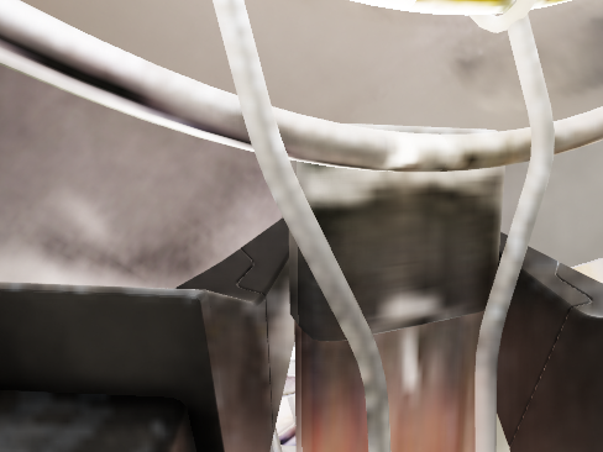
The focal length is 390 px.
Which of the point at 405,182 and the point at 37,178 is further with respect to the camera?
the point at 37,178

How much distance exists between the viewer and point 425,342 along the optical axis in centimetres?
7.4

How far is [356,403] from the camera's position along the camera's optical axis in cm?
7.0

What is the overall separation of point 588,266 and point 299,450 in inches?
14.42

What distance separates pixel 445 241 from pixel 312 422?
0.136ft

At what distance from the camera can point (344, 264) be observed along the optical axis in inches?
2.54

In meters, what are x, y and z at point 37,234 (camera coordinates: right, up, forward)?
(-0.073, -0.002, 0.113)

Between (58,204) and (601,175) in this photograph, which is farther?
(601,175)

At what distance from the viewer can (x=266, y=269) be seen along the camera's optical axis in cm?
7.0

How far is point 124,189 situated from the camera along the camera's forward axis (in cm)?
12.4

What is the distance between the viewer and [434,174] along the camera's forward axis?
68 millimetres

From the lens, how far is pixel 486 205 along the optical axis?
0.073 meters

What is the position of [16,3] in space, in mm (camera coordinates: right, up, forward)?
(-27, 21, 39)

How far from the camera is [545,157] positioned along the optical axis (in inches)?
2.31

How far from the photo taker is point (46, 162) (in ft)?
0.371

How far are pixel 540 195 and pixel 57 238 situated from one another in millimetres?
121

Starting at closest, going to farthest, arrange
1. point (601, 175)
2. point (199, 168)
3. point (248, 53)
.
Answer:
1. point (248, 53)
2. point (199, 168)
3. point (601, 175)

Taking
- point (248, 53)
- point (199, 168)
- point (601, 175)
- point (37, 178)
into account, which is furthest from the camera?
point (601, 175)

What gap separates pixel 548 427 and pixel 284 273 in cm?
5.3

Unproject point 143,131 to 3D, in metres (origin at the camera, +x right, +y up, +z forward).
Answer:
(-0.050, 0.030, 0.126)

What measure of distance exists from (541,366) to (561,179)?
0.413ft

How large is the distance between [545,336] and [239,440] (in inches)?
2.09

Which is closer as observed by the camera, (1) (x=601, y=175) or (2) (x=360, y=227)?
(2) (x=360, y=227)
